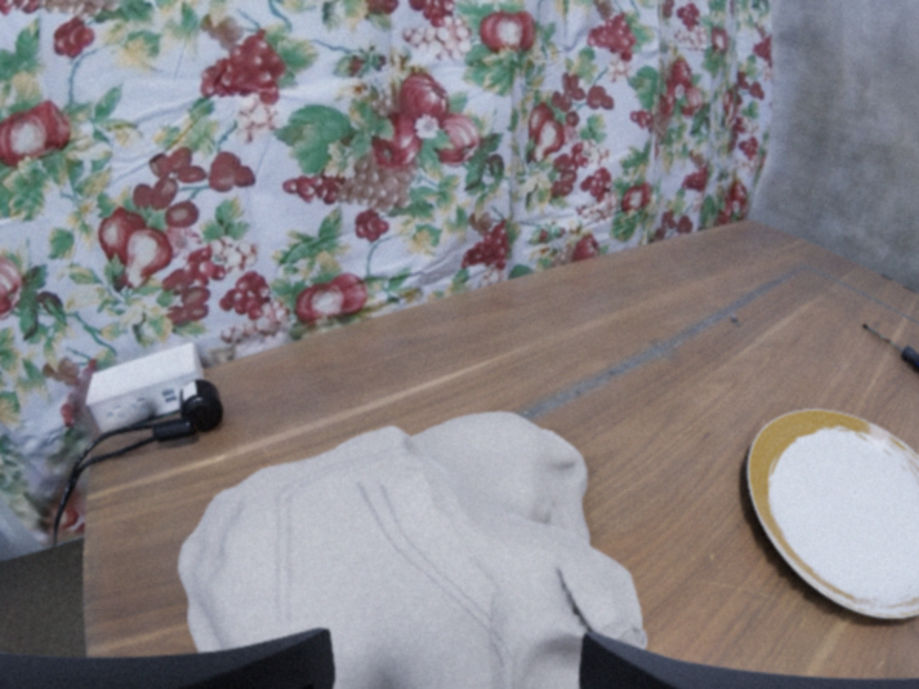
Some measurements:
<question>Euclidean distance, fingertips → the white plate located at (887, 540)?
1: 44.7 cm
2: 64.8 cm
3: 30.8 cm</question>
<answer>1: 44.7 cm</answer>
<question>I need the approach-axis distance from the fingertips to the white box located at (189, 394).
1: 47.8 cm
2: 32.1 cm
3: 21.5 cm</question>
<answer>2: 32.1 cm</answer>
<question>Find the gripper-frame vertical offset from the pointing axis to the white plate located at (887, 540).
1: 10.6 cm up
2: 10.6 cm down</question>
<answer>2: 10.6 cm down</answer>
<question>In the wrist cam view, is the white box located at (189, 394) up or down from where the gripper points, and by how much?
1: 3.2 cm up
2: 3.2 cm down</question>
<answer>1: 3.2 cm up</answer>
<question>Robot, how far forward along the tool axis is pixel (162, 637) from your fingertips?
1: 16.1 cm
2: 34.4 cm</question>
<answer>1: 16.1 cm</answer>
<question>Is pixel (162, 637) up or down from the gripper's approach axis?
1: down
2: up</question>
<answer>1: down</answer>
